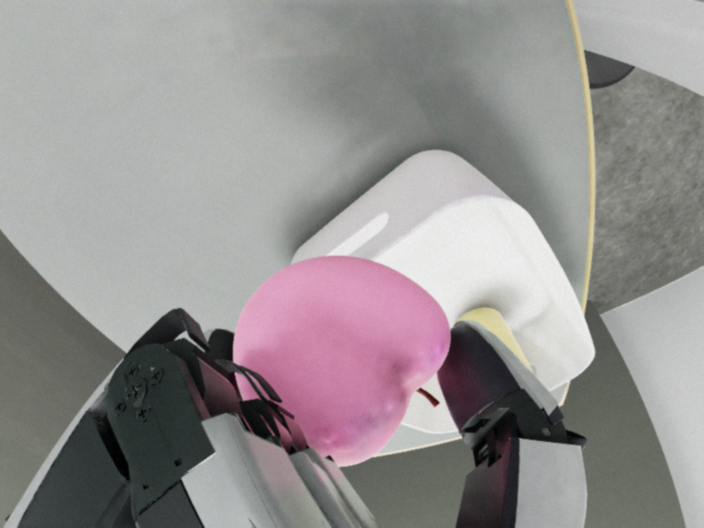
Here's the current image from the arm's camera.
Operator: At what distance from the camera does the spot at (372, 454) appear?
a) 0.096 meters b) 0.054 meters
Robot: a) 0.096 meters
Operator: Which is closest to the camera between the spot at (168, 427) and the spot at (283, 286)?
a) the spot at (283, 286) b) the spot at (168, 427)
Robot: b) the spot at (168, 427)
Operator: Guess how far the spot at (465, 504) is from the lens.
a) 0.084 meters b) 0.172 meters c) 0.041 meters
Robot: a) 0.084 meters
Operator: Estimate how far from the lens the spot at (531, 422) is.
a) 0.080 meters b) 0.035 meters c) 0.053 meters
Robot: a) 0.080 meters
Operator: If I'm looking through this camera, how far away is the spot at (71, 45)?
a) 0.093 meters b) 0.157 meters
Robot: b) 0.157 meters
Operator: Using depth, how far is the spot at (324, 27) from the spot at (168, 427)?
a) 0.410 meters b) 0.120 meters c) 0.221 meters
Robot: c) 0.221 meters
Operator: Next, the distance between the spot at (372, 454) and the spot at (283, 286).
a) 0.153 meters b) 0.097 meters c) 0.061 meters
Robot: c) 0.061 meters
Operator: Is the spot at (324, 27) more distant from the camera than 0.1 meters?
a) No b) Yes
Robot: b) Yes
